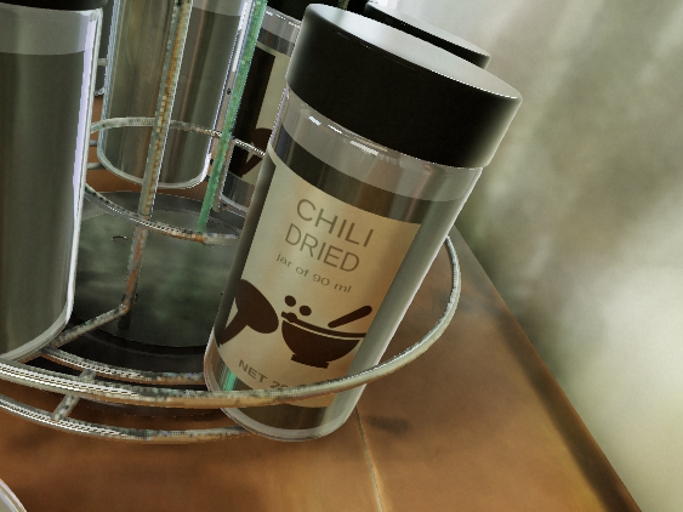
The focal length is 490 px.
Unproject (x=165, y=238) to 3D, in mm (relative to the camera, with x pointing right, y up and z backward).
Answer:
(-66, 7, -187)

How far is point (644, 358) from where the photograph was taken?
0.176 meters

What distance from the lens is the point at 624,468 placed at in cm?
17.6

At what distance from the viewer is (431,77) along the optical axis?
0.242ft

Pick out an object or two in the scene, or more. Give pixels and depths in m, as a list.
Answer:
- wire spice rack (154, 319): 0.152 m

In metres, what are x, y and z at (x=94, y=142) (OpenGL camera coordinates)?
(-0.102, 0.047, -0.207)

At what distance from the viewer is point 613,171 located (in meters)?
0.204

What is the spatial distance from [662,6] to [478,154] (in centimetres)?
17.4

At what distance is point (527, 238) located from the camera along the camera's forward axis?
0.249 m

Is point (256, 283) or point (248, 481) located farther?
point (248, 481)

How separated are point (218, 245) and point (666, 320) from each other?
0.545 ft

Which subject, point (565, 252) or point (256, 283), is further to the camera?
point (565, 252)

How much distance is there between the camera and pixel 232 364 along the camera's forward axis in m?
0.113

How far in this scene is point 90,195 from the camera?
12.7 centimetres

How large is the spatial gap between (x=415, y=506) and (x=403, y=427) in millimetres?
27

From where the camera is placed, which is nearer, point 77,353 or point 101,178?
point 77,353

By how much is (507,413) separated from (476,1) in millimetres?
294

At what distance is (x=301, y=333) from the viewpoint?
102 mm
